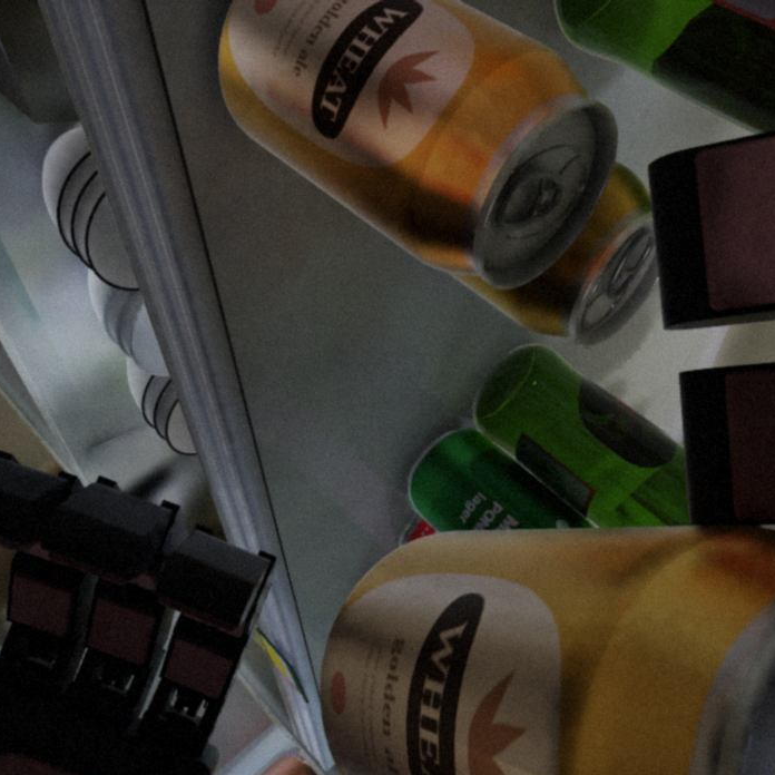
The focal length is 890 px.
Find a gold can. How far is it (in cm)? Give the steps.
Position in the image: (487, 117)
Edges: (346, 207), (477, 10)
Size in pixels = √((477 − 346)² + (207 − 10)²) = 237 px
True size ≈ 6.3 cm
Distance from the camera = focal length × true size ÷ size in pixels = 890 × 6.3 ÷ 237 = 23.7 cm
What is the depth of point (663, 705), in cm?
10.3
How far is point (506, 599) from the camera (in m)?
0.14
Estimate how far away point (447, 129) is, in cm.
21.9
